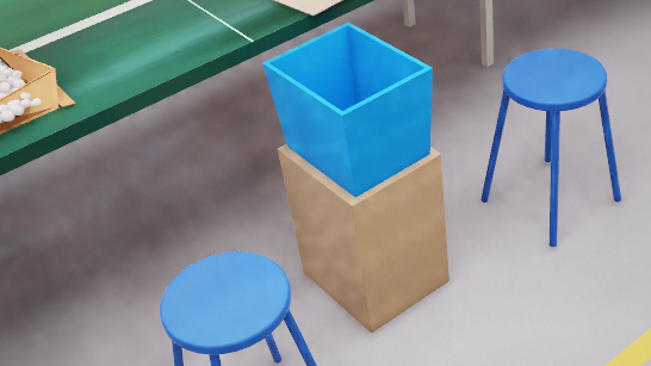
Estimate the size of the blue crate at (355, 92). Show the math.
Actual size ≈ 39.9 cm
Edges: (324, 33), (392, 176)
Size in pixels = √((392 − 324)² + (176 − 33)²) = 158 px
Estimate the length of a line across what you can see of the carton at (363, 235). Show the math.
Actual size ≈ 41.7 cm
Edges: (297, 240), (445, 230)
Size in pixels = √((445 − 297)² + (240 − 230)²) = 148 px
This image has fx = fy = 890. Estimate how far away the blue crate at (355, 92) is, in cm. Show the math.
Depth = focal length × actual size / size in pixels = 890 × 39.9 / 158 = 224.8 cm
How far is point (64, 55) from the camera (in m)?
2.140
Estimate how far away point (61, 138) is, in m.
1.898
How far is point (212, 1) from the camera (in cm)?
228.0
